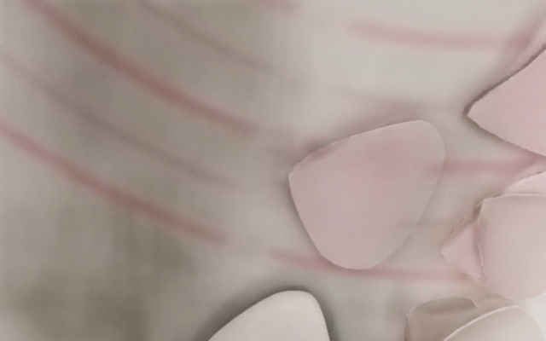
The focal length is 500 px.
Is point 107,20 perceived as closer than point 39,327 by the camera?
Yes

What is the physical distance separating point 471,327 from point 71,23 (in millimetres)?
104

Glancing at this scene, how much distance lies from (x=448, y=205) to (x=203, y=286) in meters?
0.06

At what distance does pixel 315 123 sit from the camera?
3.95 inches

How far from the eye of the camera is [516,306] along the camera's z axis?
106 mm

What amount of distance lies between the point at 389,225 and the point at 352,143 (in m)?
0.02

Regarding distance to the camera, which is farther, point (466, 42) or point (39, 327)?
point (39, 327)

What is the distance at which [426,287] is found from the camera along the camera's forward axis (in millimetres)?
112

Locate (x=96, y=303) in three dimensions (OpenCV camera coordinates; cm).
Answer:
(-4.0, 3.0, 11.4)

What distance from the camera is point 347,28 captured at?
0.310ft

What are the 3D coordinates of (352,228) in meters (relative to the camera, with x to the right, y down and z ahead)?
(0.017, 0.012, 0.105)

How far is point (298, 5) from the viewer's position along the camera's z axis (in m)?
0.09

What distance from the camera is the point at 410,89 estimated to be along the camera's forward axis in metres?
0.10

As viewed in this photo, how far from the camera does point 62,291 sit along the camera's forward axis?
113mm

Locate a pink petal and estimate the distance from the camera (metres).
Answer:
(345,216), 0.104 metres

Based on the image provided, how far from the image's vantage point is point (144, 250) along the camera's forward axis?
0.359 feet

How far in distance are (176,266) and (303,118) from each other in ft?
0.14
